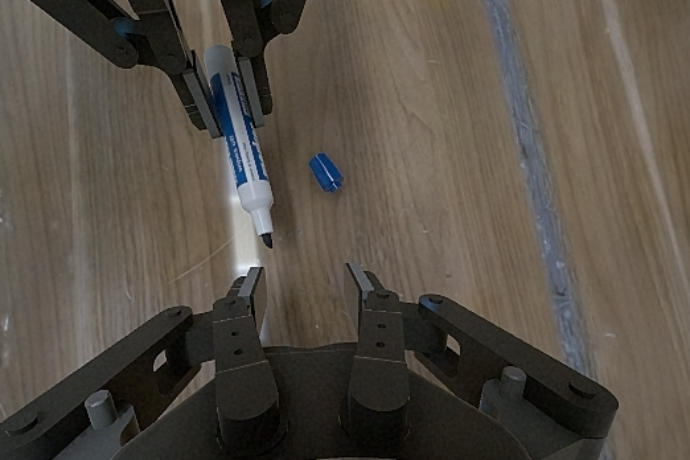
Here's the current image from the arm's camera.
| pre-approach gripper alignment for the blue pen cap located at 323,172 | 0.015 m to the right; 0.052 m up. |
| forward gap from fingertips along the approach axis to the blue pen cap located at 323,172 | 0.079 m. |
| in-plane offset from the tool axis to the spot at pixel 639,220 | 0.266 m to the right; 0.015 m up. |
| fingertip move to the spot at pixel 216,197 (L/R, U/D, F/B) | 0.065 m to the left; 0.033 m up; 0.090 m forward. |
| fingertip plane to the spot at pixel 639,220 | 0.077 m. |
